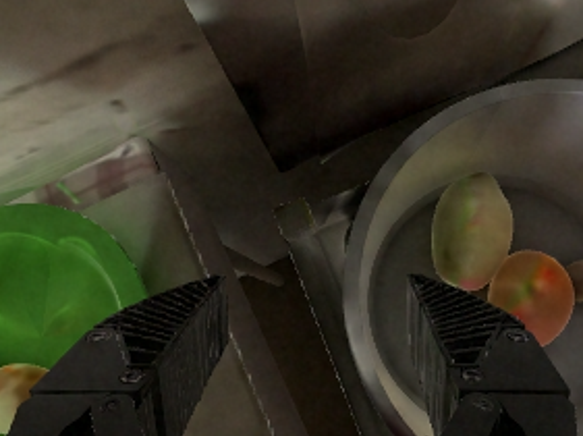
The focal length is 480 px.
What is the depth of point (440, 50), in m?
0.321
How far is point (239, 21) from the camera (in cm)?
24.2
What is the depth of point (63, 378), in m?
0.107
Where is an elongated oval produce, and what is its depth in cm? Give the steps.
Position in the image: (476, 200)
Opposite edges: (431, 231), (512, 231)
Apparent span = 512 - 431 = 81 px
Physical span ≈ 4.7 cm
Distance from the camera = focal length × physical span / apparent span = 480 × 4.7 / 81 = 27.9 cm
